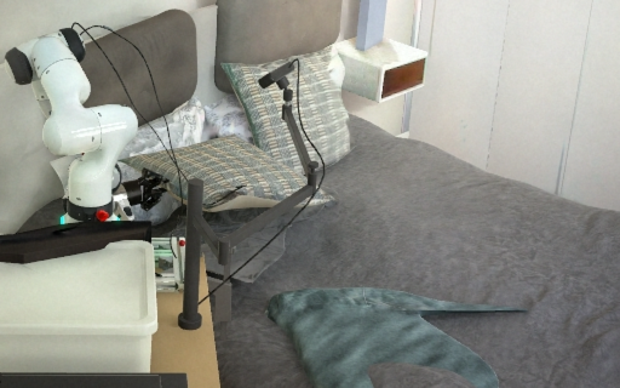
Q1. which one closer to camera, the teal blanket at pixel (349, 330) or the spot at pixel (165, 346)?
A1. The spot at pixel (165, 346) is closest.

Q2. which one closer to camera, the spot at pixel (477, 182) or the spot at pixel (260, 182)?
A2. The spot at pixel (260, 182) is closest.

Q3. The spot at pixel (264, 209) and the teal blanket at pixel (349, 330): distance? No need to be exact.
A3. My estimate is 0.7 m.

Q4. How far back from the lens is the spot at pixel (607, 285)? No need to be exact.
A4. Approximately 4.3 m.

Q5. Say whether the spot at pixel (264, 209) is located less than 10 m from the camera that shot this.
A5. yes

